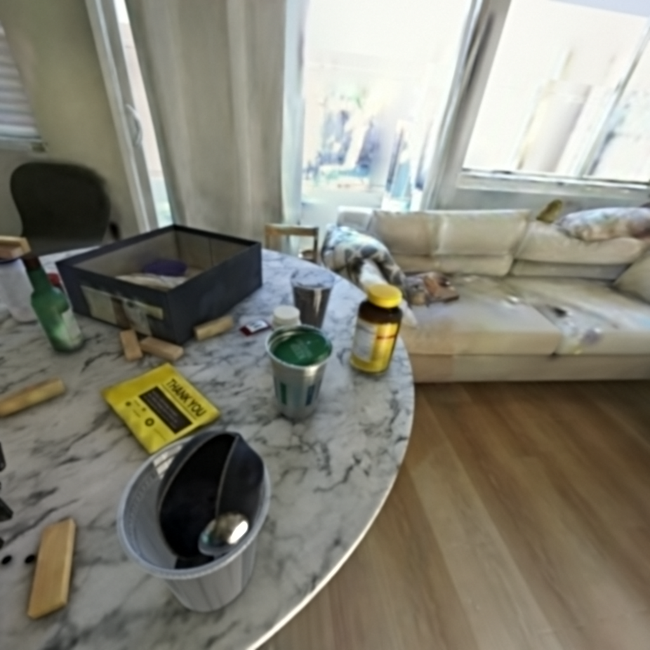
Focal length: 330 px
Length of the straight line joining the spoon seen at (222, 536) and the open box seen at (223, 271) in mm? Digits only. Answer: 526
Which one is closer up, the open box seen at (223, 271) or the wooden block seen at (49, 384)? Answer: wooden block
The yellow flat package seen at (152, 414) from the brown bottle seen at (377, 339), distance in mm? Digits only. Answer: 358
